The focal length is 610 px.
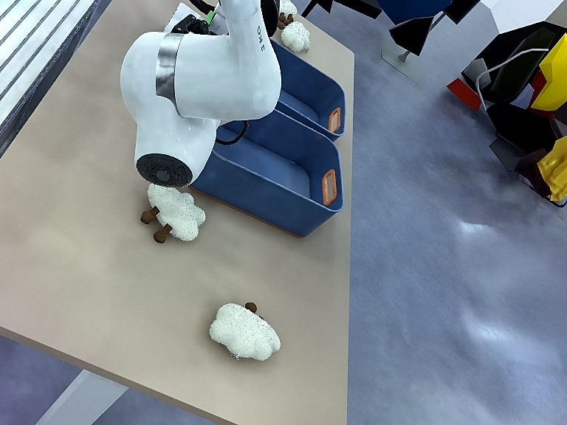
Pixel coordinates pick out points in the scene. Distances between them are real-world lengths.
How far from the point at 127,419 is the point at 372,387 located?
97.6cm

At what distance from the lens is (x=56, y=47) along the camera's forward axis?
4.080ft

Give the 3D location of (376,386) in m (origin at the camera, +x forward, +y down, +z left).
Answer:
(2.276, 0.652, -0.350)

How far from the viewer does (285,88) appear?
1345 mm

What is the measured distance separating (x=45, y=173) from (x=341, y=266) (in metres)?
0.54

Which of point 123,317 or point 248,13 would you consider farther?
point 123,317

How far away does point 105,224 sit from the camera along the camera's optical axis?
2.823 ft

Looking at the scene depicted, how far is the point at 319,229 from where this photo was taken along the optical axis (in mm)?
1143

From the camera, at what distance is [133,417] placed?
1.66m

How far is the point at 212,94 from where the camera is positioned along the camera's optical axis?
0.67 meters

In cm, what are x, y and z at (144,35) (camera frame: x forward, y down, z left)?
(69.2, -20.2, 15.9)

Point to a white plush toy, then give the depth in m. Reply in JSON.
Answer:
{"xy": [190, 218], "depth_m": 0.911}

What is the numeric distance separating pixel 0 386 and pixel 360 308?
1.42 meters

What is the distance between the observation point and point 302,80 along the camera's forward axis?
133.1 centimetres

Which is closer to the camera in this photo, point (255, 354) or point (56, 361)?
point (255, 354)

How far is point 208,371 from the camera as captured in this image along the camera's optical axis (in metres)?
0.82

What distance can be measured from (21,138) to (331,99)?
692 mm

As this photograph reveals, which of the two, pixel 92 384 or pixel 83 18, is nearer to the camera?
pixel 92 384
